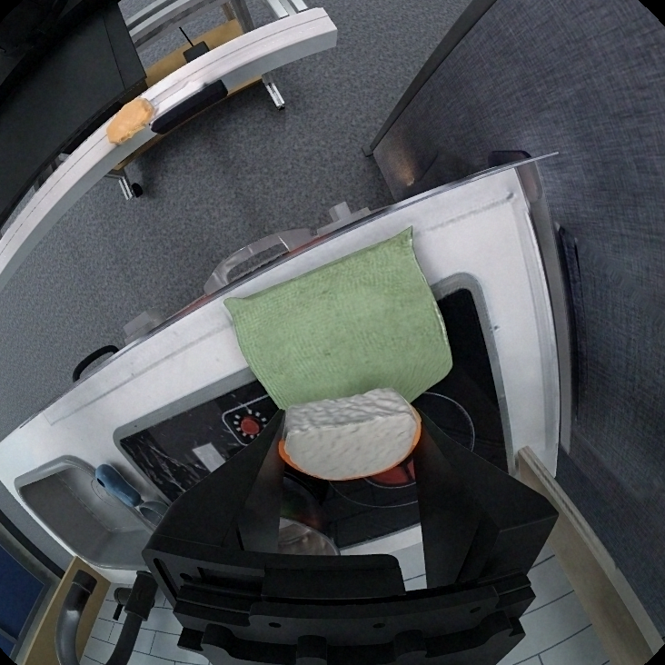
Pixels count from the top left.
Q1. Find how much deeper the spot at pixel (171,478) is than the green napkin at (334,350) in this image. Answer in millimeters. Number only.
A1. 43

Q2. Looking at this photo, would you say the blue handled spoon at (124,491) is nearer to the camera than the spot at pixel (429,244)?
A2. No

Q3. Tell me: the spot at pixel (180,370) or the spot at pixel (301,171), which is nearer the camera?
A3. spot at pixel (180,370)

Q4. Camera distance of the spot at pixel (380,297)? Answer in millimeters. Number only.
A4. 156

